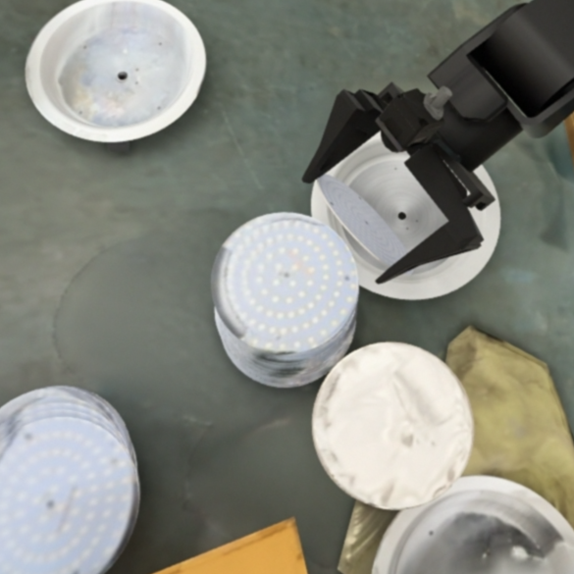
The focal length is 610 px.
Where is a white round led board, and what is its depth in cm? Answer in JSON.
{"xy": [345, 197], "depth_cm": 50.7}
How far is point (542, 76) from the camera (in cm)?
38.4
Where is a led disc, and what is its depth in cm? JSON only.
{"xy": [26, 490], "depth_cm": 39.6}
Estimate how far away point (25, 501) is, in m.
0.39
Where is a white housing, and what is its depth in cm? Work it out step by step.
Position in the image: (146, 81)
Opposite edges: (56, 126), (175, 7)
Span in pixels = √((175 − 56)² + (126 − 7)²) = 168 px
Real span ≈ 16.5 cm
Distance from the camera = focal length × real span ÷ span in pixels = 610 × 16.5 ÷ 168 = 59.9 cm
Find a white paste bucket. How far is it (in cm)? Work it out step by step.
Position in the image: (409, 410)
Opposite edges: (392, 342), (392, 510)
Span in pixels = 510 − 342 = 168 px
Real span ≈ 10.9 cm
Distance from the camera = focal length × real span ÷ span in pixels = 610 × 10.9 ÷ 168 = 39.6 cm
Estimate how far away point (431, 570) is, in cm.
46.5
